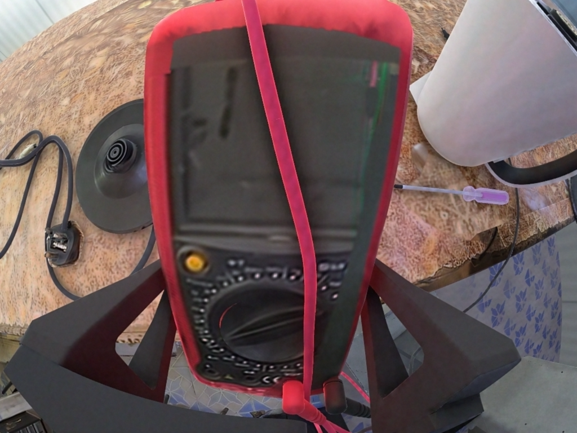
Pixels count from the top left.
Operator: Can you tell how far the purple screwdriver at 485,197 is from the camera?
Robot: ~23.8 cm.
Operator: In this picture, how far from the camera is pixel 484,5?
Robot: ~9.8 cm.
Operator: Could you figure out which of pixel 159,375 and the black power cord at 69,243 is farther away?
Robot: The black power cord at 69,243.
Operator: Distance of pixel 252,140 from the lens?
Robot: ~6.5 cm.
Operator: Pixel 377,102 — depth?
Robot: ~6.2 cm.
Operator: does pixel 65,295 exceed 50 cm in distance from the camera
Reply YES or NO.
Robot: NO.
